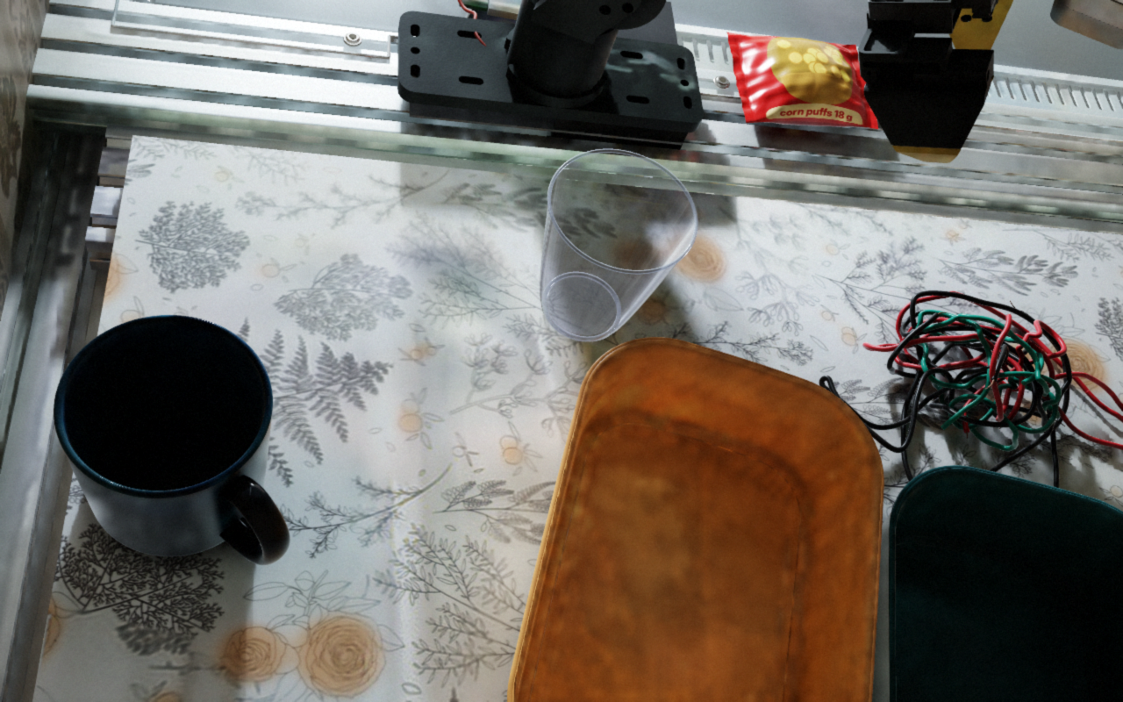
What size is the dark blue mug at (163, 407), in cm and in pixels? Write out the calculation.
Actual span: about 11.4 cm
Edge pixels: (152, 315), (181, 556)
Span in the image = sqrt((181 - 152)^2 + (556 - 315)^2) = 243 px
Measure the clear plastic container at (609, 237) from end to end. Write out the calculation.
Actual span: about 10.3 cm
Edge pixels: (541, 304), (662, 165)
Span in the image = sqrt((662 - 541)^2 + (304 - 165)^2) = 184 px
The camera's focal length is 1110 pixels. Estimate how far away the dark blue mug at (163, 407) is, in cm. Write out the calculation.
Depth = focal length * actual span / span in the image = 1110 * 11.4 / 243 = 52.1 cm
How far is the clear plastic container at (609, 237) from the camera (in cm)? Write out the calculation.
Depth = focal length * actual span / span in the image = 1110 * 10.3 / 184 = 62.1 cm
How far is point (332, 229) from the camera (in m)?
0.65
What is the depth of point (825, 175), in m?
0.77
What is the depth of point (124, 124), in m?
0.69
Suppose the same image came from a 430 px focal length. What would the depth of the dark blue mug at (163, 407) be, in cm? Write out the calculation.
Depth = focal length * actual span / span in the image = 430 * 11.4 / 243 = 20.2 cm
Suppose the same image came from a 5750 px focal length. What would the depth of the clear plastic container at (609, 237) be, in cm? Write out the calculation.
Depth = focal length * actual span / span in the image = 5750 * 10.3 / 184 = 321.9 cm
